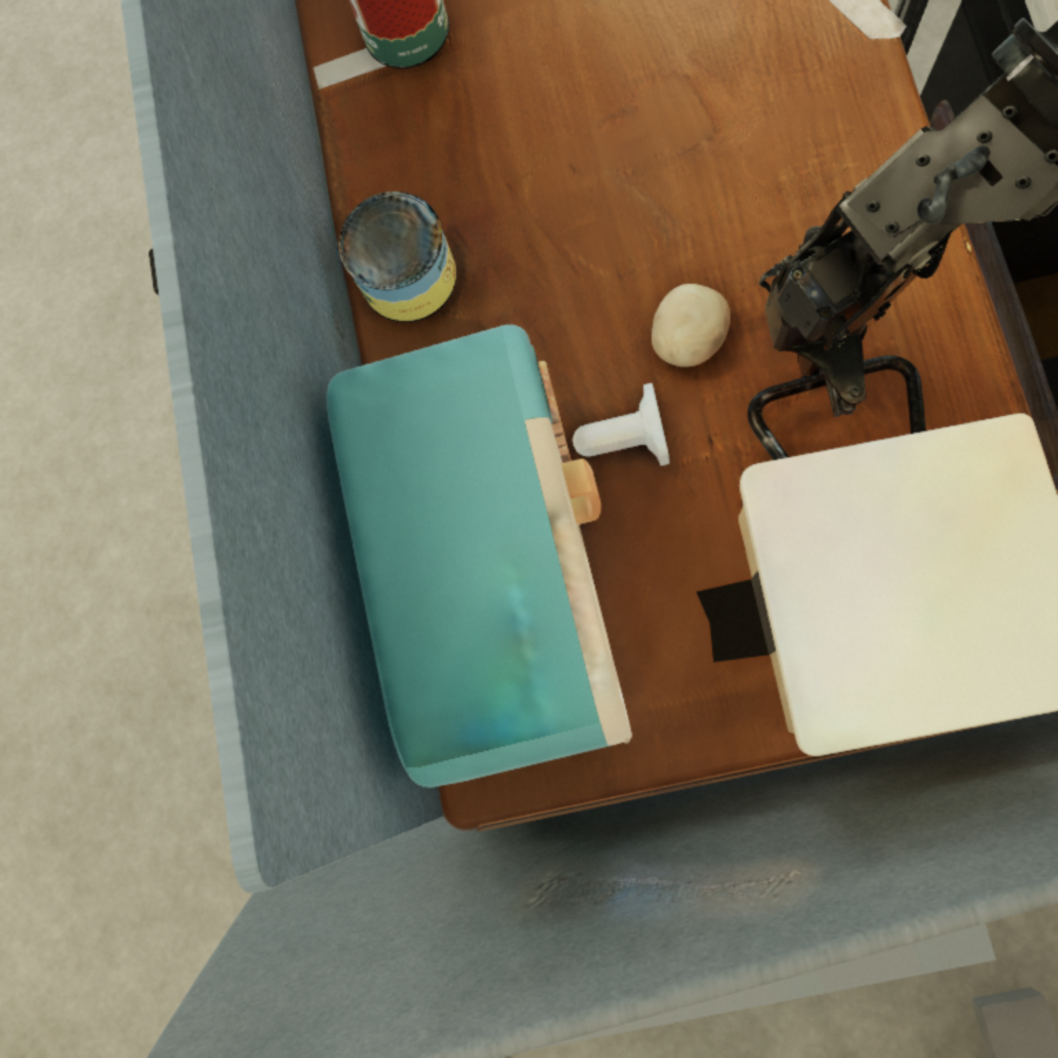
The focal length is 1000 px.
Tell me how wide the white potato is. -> 45 mm
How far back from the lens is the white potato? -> 597 mm
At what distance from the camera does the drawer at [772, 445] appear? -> 566 mm
